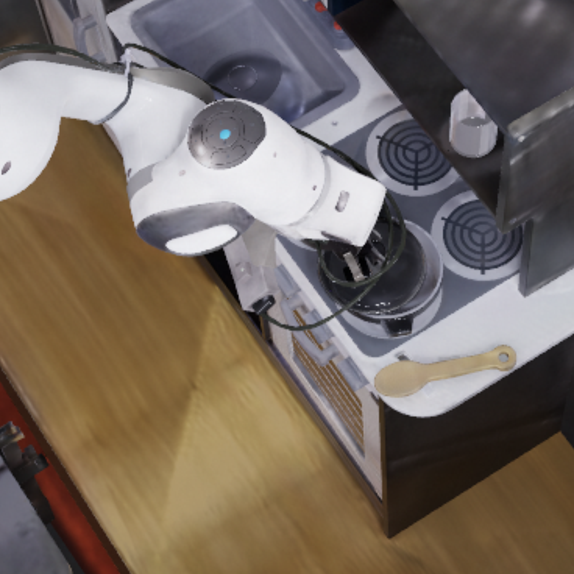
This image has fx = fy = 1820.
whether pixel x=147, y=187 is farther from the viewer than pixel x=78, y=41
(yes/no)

No.

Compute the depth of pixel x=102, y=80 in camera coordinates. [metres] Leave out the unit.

1.68

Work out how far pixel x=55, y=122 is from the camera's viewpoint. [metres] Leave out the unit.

1.58

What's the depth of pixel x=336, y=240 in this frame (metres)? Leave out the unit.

1.76

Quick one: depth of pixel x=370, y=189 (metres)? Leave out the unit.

1.74

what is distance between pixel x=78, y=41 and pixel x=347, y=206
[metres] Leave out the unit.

0.68

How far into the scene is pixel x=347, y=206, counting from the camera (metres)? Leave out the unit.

1.74

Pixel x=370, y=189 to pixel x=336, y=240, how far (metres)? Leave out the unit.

0.06

